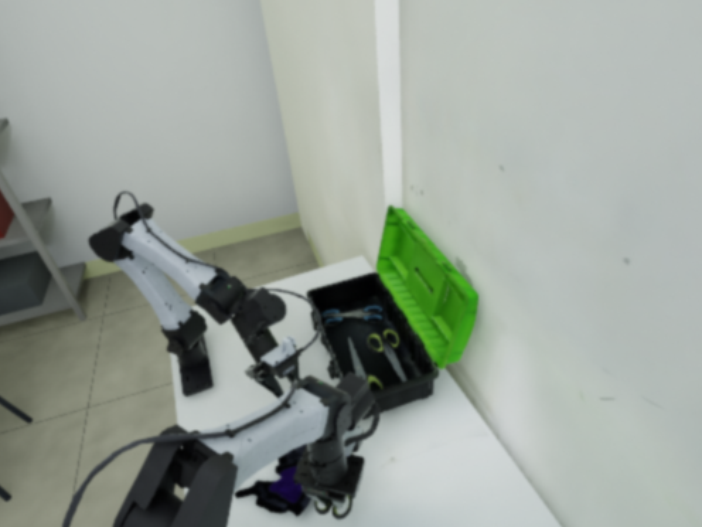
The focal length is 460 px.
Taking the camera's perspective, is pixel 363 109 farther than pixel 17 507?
No

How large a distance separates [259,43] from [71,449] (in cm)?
198.5

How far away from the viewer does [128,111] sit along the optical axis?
89.81 inches

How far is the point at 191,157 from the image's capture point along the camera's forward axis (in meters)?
2.505

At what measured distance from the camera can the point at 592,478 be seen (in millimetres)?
686

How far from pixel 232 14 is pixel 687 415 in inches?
92.28

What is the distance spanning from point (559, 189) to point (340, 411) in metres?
0.408

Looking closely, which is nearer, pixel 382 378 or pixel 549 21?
pixel 549 21

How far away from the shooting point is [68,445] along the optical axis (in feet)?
6.006

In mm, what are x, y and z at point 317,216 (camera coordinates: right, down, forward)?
(-159, -228, 2221)

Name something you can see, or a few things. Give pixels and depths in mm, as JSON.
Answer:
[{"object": "green handled scissors", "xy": [384, 339], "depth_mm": 1146}, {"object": "toolbox", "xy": [396, 285], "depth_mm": 1185}]

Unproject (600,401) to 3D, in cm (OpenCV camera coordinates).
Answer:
(33.5, 18.5, 62.1)

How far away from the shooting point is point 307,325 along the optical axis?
1.226 meters

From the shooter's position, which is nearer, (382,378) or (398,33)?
(398,33)

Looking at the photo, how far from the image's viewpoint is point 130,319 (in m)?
2.391

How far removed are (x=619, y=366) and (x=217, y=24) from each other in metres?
2.265

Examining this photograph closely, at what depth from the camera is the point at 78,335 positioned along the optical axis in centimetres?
233.1

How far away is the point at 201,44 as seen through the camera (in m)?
2.215
